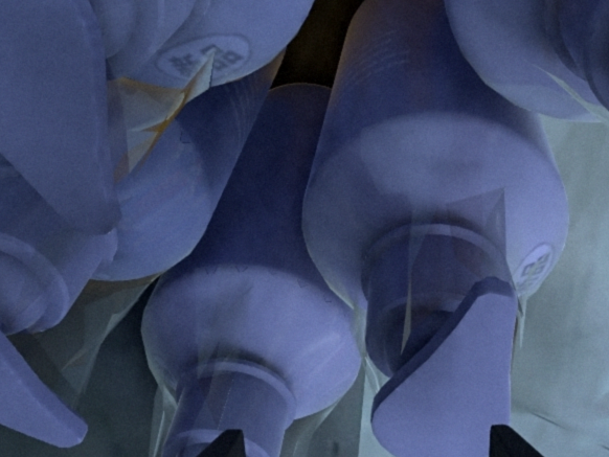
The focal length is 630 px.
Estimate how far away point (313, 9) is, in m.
0.308
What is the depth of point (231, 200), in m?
0.241
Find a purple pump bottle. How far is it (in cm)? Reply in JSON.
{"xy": [456, 229], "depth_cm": 14.3}
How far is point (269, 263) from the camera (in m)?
0.209
